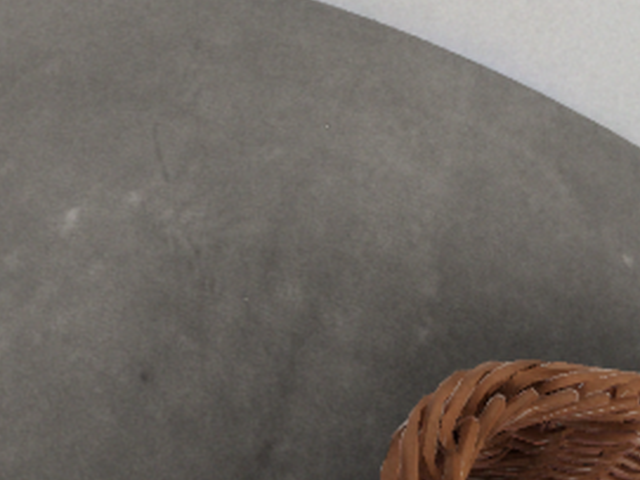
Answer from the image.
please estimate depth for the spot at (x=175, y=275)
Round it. 0.23 m.
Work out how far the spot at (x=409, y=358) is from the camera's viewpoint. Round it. 0.23 m.
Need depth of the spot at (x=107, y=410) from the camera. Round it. 0.20 m.
